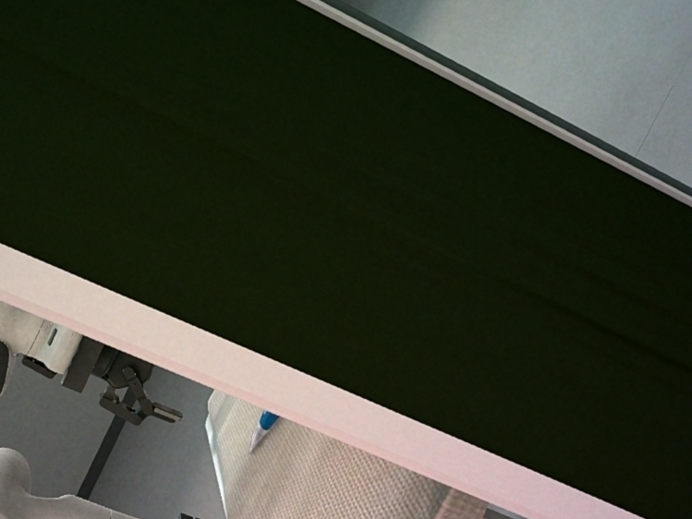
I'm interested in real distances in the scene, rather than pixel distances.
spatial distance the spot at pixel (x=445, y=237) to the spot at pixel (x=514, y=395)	18.1 centimetres
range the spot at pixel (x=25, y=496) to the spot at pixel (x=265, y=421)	43.3 centimetres
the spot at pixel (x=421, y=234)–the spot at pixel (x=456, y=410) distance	20.6 centimetres
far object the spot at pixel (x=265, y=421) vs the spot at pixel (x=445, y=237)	the spot at pixel (x=265, y=421)
